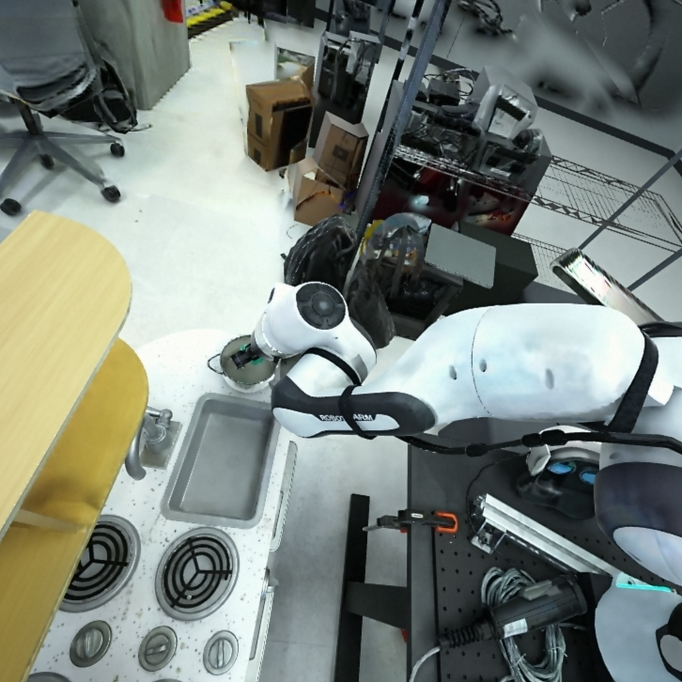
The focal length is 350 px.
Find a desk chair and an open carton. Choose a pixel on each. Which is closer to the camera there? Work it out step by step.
Desk chair: pixel (9, 15), depth ≈ 130.8 cm
Open carton: pixel (285, 131), depth ≈ 210.3 cm
Compare the depths: 130.8 < 210.3
Closer to the camera: desk chair
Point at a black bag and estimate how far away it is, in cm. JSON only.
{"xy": [355, 297], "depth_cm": 134.6}
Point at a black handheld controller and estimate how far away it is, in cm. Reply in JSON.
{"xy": [540, 613], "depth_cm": 52.8}
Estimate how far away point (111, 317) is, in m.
0.373
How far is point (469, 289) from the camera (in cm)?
173.0
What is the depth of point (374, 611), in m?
0.853
